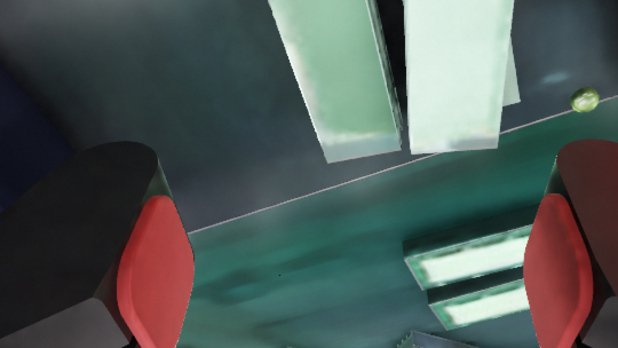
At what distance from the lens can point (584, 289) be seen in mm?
81

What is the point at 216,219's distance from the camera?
1.107 ft

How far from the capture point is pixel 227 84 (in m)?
0.258

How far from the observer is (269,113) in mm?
269

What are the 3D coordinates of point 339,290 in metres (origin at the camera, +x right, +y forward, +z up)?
(0.030, 0.387, -0.098)

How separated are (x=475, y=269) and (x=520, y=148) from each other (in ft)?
0.346

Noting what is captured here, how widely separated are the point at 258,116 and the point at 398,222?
0.134 meters

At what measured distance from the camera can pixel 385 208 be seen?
31.7 centimetres

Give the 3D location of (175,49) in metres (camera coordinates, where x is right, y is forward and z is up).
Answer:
(-0.072, 0.247, 0.070)

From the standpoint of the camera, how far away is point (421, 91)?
0.186m

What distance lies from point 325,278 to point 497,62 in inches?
9.96

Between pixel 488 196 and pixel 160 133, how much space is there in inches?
8.84

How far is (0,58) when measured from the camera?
0.865ft

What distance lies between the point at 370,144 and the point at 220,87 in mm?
96

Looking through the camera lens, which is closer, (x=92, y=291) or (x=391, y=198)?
(x=92, y=291)

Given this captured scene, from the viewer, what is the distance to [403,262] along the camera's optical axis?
356 millimetres

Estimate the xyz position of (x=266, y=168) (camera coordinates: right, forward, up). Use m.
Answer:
(-0.026, 0.299, 0.005)

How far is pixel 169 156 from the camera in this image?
11.82 inches

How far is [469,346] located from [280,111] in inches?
12.41
